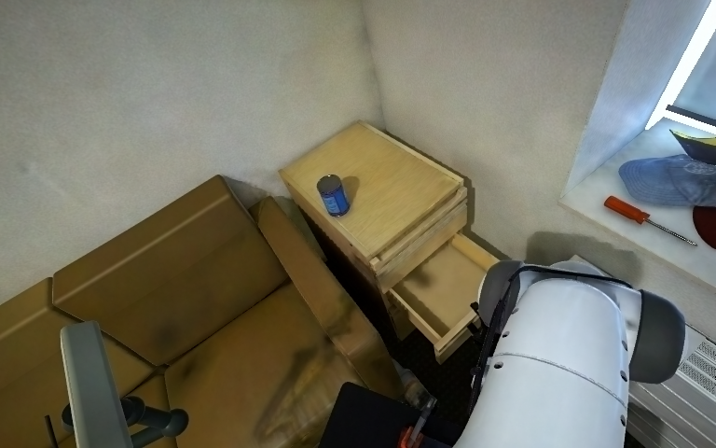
[request] Does the gap between the lens and the drawer @ (x=384, y=279) exceed 70 cm?
[reply] Yes.
[request] how far away is the blue can @ (x=333, y=189) from the camera in this shot
Tell me briefly.
[reply] About 97.5 cm from the camera.
[request] Which has the larger depth value, pixel (x=256, y=389) or the blue cap @ (x=697, y=182)? Answer in a sentence.
[reply] Pixel (x=256, y=389), it's more distant.
[request] How far back from the lens is pixel (x=656, y=123)? Tell me briefly.
[reply] About 93.9 cm.
